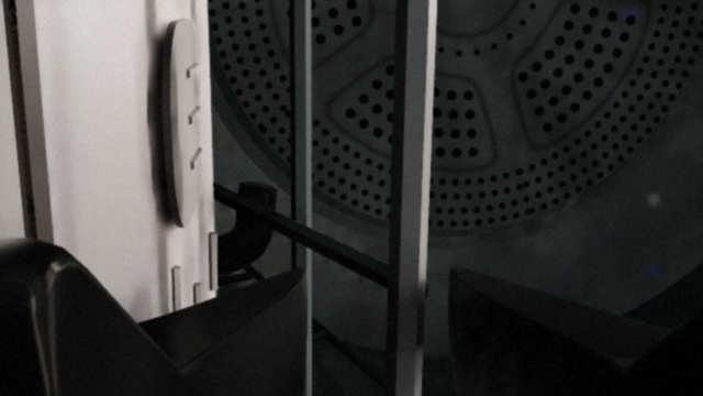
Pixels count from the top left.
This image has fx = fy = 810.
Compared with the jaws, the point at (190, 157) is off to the left.
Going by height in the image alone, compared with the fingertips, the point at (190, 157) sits higher.
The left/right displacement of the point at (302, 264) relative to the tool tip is 1.3 centimeters to the left.
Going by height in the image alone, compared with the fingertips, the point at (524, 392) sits lower.
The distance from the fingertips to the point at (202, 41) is 6.9 centimeters.
